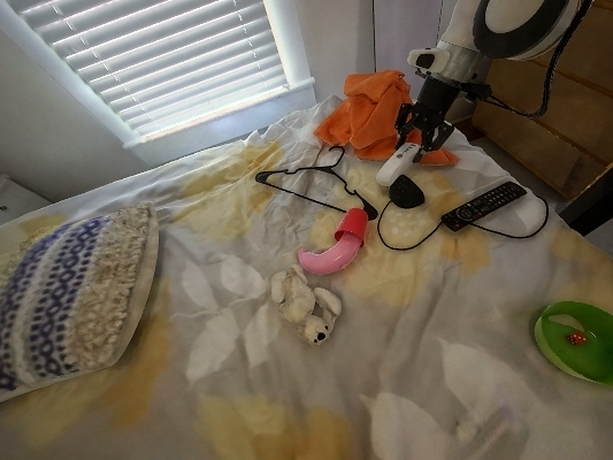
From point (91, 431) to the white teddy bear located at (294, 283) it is 20.4 inches.
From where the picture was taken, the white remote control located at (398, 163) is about 21.1 inches away.
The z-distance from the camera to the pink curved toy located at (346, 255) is 20.6 inches.
